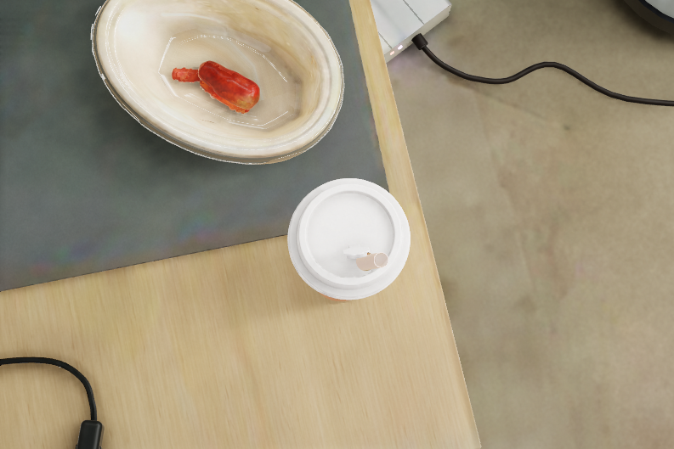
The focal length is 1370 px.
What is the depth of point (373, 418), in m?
1.173
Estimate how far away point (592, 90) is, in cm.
203.8
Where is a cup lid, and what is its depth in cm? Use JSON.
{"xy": [320, 255], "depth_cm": 101.6}
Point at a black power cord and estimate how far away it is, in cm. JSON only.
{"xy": [88, 429], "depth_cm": 113.1}
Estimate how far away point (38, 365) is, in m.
1.162
